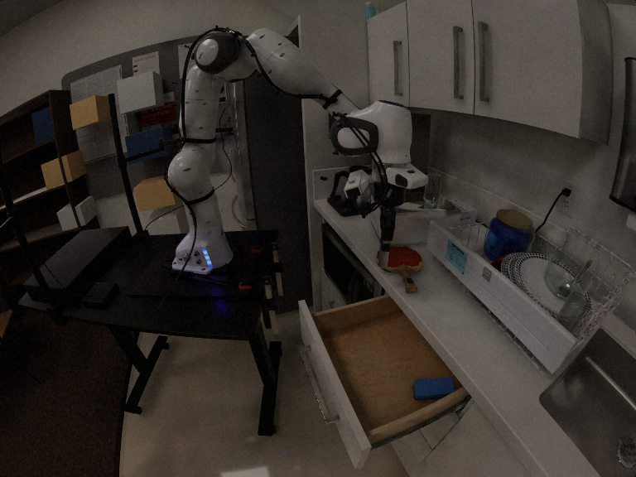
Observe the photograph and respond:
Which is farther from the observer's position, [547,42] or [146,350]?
[146,350]

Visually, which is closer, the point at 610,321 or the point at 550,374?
the point at 550,374

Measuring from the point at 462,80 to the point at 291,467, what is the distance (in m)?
1.635

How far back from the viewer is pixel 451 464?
52.7 cm

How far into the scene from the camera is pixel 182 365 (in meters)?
1.431

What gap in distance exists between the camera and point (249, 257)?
0.958 metres

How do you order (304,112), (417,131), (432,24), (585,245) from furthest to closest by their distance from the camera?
(304,112)
(417,131)
(432,24)
(585,245)

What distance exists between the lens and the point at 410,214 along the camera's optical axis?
0.882 metres

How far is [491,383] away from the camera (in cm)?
42.7

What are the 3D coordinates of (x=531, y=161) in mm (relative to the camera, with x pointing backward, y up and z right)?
(-770, 287, 791)

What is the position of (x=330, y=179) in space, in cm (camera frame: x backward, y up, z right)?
(-134.9, 29.7, 6.0)

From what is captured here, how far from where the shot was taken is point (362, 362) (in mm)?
702

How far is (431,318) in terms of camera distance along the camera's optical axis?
0.617m

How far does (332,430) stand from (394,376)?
72.8 cm

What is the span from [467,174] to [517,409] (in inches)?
40.92

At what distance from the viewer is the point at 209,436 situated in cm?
104.1

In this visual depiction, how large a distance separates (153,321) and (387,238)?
69.6 cm
